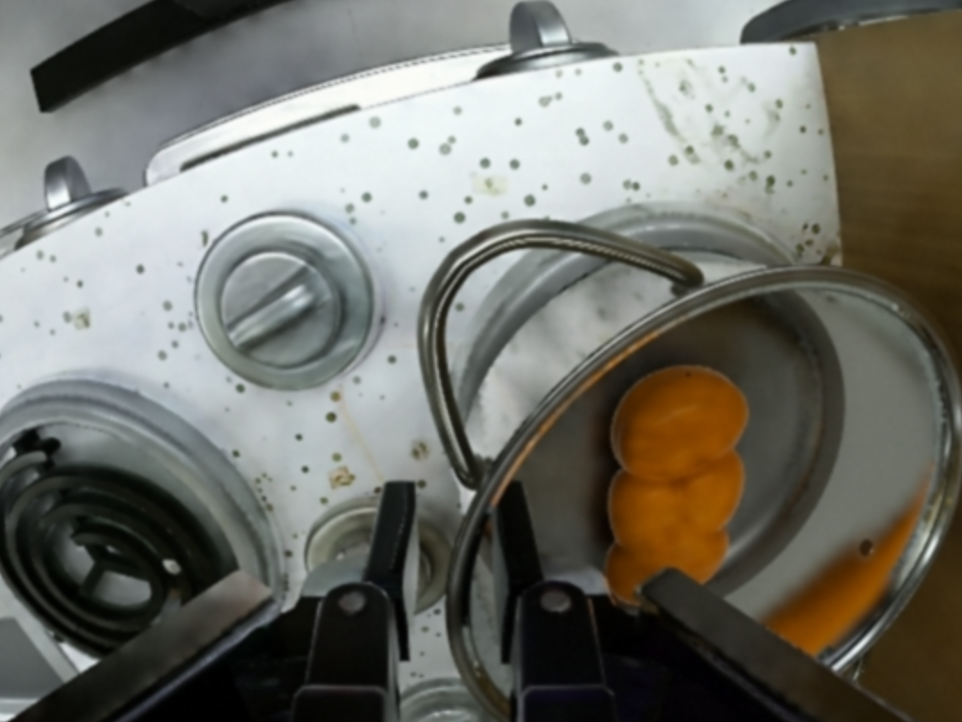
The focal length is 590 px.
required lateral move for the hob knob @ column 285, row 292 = left
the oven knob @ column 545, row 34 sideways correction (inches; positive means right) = 1.1
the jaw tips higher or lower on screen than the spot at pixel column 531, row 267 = lower
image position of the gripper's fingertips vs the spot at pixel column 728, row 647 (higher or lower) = higher
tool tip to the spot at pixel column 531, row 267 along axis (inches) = 1.7
